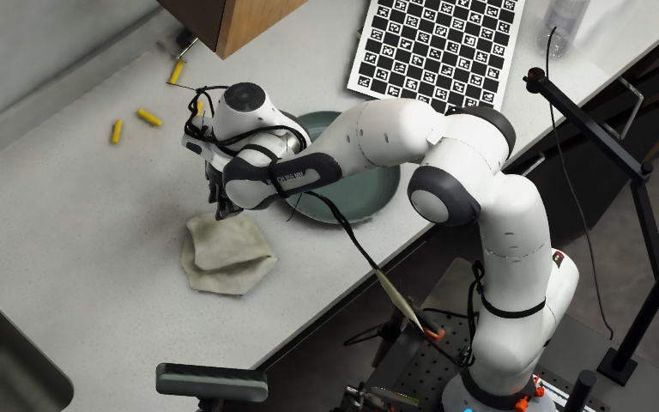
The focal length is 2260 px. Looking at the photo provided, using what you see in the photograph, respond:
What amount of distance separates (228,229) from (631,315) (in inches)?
56.47

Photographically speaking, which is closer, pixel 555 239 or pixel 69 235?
pixel 69 235

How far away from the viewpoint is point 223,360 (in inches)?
155.94

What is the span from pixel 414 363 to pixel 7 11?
0.975 metres

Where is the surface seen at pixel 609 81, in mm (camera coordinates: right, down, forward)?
(556, -246, 4479)

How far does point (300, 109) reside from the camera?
4.292 meters

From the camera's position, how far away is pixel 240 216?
13.543ft

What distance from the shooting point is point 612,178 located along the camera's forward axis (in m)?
5.108

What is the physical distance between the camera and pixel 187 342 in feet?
13.024

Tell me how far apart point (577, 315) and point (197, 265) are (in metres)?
1.409

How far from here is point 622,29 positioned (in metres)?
4.537

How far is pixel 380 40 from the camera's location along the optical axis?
4386 millimetres

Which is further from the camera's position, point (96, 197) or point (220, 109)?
point (96, 197)

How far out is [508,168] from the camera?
4.364 m

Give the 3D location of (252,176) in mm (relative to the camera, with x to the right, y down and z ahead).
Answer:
(-127, -49, 3741)

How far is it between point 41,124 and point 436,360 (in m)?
0.848

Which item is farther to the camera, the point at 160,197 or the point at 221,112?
the point at 160,197
